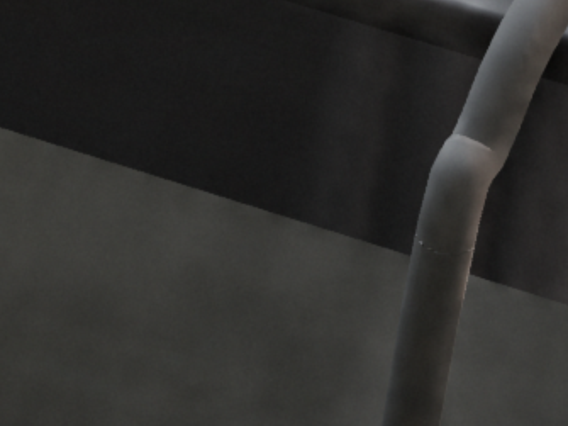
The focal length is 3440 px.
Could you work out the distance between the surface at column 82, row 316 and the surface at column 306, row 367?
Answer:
0.10 m
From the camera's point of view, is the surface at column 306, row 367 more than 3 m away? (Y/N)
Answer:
N
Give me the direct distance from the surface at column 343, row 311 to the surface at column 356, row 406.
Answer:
0.05 m
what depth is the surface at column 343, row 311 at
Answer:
1.44 m
